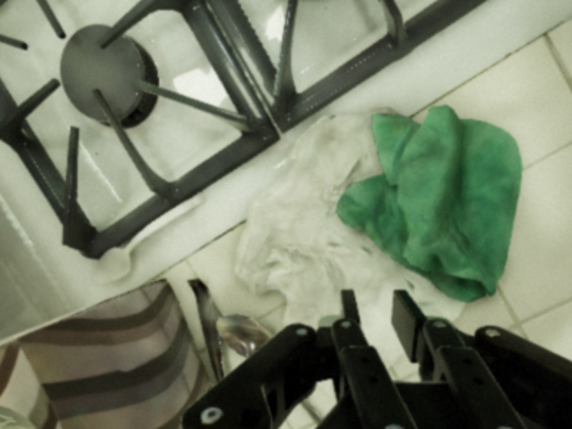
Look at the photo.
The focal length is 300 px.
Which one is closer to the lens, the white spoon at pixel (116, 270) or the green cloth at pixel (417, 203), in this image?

the green cloth

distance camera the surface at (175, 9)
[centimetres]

27.4 cm

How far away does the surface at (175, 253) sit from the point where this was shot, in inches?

11.4 in

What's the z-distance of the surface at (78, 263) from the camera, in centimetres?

31.7 cm

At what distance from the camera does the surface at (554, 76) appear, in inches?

8.7 in

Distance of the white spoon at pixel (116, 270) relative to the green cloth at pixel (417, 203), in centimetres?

28.4 cm

